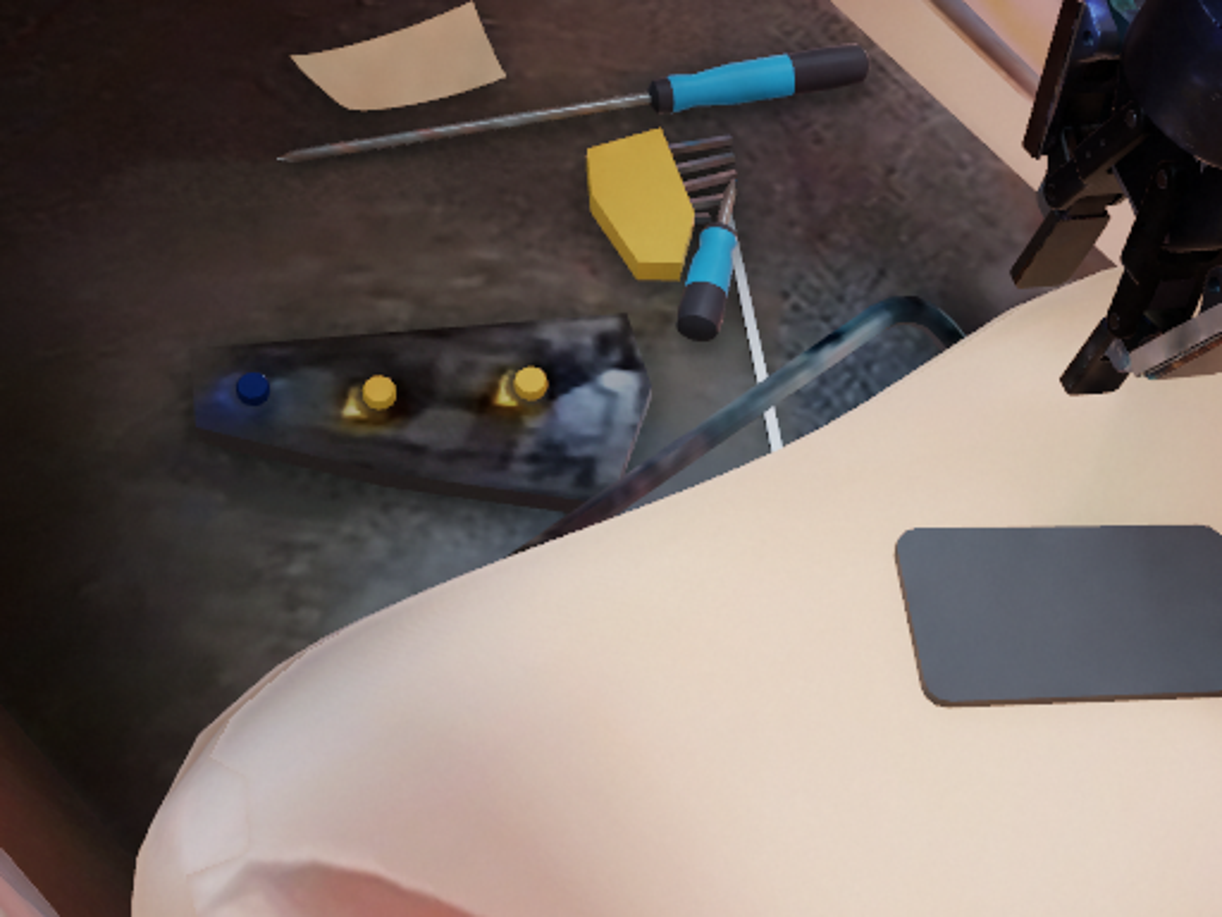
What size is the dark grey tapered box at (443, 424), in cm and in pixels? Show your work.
Real span ≈ 19.3 cm
Endpoints: (209, 444), (646, 408)
Apparent span = √((646 − 209)² + (444 − 408)²) = 438 px
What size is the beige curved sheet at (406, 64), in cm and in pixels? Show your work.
Real span ≈ 8.6 cm
Endpoints: (322, 90), (487, 40)
Apparent span = √((487 − 322)² + (90 − 40)²) = 172 px
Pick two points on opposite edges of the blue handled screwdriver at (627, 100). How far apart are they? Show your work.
Real span ≈ 28.8 cm
Endpoints: (277, 159), (868, 61)
Apparent span = √((868 − 277)² + (159 − 61)²) = 599 px
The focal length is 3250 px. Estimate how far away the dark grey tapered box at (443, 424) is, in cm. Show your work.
Distance from the camera = focal length × real span ÷ apparent span = 3250 × 19.3 ÷ 438 = 143.2 cm
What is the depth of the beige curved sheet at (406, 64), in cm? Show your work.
Distance from the camera = focal length × real span ÷ apparent span = 3250 × 8.6 ÷ 172 = 162.5 cm
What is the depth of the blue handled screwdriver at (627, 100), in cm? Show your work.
Distance from the camera = focal length × real span ÷ apparent span = 3250 × 28.8 ÷ 599 = 156.3 cm
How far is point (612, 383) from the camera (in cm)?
145.1
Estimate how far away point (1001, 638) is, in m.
1.12
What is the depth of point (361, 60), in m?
1.54
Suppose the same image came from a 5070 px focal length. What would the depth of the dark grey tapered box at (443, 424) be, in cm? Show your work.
Distance from the camera = focal length × real span ÷ apparent span = 5070 × 19.3 ÷ 438 = 223.4 cm
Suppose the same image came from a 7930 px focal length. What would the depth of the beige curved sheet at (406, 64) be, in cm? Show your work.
Distance from the camera = focal length × real span ÷ apparent span = 7930 × 8.6 ÷ 172 = 396.5 cm
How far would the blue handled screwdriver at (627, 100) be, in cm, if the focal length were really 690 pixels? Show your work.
Distance from the camera = focal length × real span ÷ apparent span = 690 × 28.8 ÷ 599 = 33.2 cm
